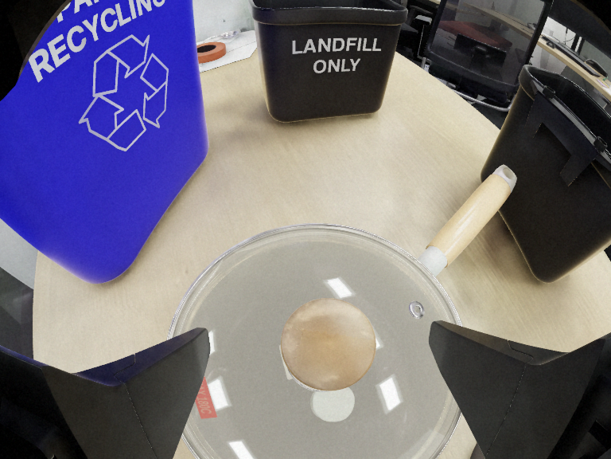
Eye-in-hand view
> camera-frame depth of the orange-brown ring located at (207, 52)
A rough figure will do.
20 inches
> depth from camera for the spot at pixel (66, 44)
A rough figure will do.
4 inches
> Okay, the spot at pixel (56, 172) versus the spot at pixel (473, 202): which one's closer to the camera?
the spot at pixel (56, 172)
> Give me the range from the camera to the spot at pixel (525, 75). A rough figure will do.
8 inches
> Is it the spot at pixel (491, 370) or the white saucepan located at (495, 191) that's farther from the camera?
the white saucepan located at (495, 191)
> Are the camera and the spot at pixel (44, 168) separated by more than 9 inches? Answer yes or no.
no
